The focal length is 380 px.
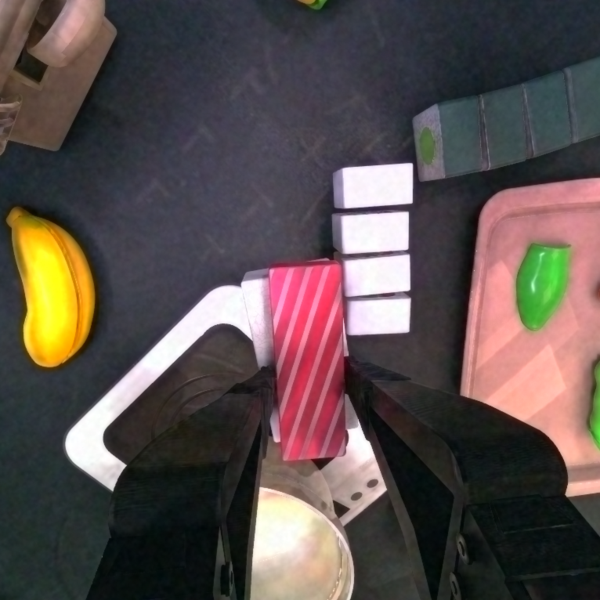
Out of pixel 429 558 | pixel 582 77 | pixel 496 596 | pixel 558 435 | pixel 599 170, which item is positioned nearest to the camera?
pixel 496 596

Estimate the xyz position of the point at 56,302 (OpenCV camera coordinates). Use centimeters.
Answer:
(-13.3, 0.1, 20.8)

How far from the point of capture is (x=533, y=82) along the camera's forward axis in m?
0.19

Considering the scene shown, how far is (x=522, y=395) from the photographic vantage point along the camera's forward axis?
0.890ft

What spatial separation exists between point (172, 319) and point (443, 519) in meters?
0.20

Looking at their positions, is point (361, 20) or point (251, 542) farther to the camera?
point (361, 20)

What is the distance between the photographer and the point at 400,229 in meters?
0.20

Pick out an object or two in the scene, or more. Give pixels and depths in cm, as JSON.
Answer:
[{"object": "yellow banana", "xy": [52, 332], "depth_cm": 21.2}, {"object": "white rectangular block", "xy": [393, 231], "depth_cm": 20.2}, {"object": "red striped block", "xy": [314, 393], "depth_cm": 13.9}, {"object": "dark green block", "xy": [544, 124], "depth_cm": 19.2}]

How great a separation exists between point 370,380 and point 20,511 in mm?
302

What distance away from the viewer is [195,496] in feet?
0.22

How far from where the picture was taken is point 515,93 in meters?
0.19

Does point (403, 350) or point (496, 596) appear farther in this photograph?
point (403, 350)

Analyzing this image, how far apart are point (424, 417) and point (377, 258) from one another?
0.13m

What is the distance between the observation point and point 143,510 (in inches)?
2.60

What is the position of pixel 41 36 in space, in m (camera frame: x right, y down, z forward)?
(-0.097, -0.099, 0.143)

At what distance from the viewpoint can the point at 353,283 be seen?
8.14 inches

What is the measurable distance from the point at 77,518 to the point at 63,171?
0.24 meters

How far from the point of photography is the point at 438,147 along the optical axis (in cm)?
19.7
